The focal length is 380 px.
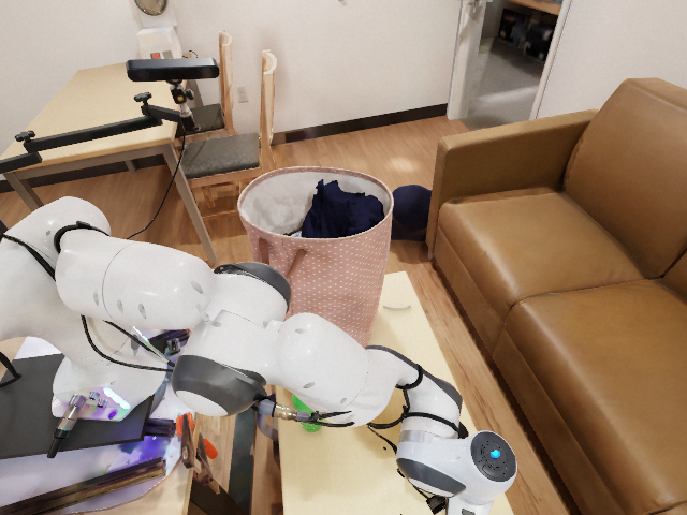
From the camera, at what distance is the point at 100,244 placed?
0.465 meters

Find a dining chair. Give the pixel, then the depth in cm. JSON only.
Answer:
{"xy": [203, 163], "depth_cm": 199.5}

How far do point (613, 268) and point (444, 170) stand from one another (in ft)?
2.252

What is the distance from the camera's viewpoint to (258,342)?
46.8 centimetres

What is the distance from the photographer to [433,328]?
172.8 cm

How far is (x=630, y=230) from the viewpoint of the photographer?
4.643 feet

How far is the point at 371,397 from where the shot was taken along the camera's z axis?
49.8cm

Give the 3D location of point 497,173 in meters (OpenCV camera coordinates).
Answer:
(0.651, -0.360, 1.654)

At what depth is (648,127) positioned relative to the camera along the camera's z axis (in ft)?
4.485

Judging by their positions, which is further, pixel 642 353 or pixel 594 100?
pixel 594 100

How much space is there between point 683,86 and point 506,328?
106.6 cm

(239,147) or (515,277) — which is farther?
(239,147)

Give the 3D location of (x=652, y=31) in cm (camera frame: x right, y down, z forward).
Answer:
(114.0, -84.0, 147.9)

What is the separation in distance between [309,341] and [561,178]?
1.708 meters

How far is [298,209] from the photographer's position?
1152 mm

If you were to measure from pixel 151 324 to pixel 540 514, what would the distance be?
1.349 meters

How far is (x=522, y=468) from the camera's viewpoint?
4.302ft

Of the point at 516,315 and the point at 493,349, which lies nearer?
the point at 516,315
